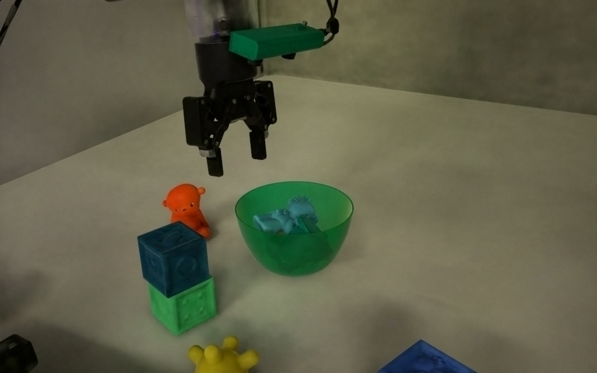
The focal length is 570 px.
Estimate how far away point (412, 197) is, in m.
0.94
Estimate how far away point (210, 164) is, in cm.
72.0
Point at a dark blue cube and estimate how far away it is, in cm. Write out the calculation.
Location: (173, 261)
Endpoints: (162, 226), (186, 289)
Size in the image = √((186 − 162)² + (289 − 226)²) = 67 px
True size ≈ 7.5 cm
Distance = focal length × true size ÷ size in the image = 570 × 7.5 ÷ 67 = 63.8 cm
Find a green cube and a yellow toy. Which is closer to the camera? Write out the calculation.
Green cube: at (193, 315), depth ≈ 63.7 cm
Yellow toy: at (207, 364), depth ≈ 51.3 cm
Depths: 51.3 < 63.7
Closer to the camera: yellow toy
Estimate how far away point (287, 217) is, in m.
0.75
